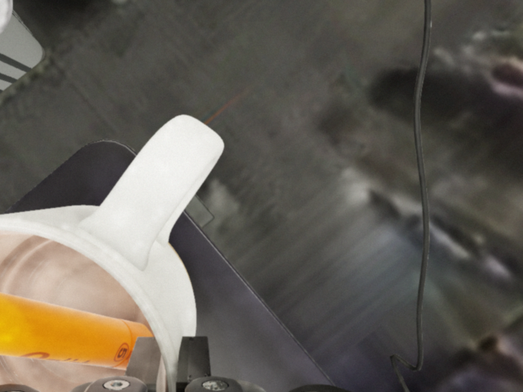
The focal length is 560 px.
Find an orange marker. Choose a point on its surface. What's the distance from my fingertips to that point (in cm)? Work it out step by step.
Where the fingertips would meet: pixel (173, 374), depth ≈ 15.4 cm
Orange marker: pixel (102, 335), depth ≈ 19.0 cm
Ahead = object depth - fingertip depth = 19.0 - 15.4 = 3.6 cm
Right of the fingertips ≈ -2.6 cm
Down from the fingertips ≈ -0.2 cm
Total distance = √(ahead² + right² + down²) = √(3.6² + (-2.6)² + (-0.2)²) = 4.4 cm
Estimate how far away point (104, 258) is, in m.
0.131
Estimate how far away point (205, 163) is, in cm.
14.7
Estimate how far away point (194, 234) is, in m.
0.286
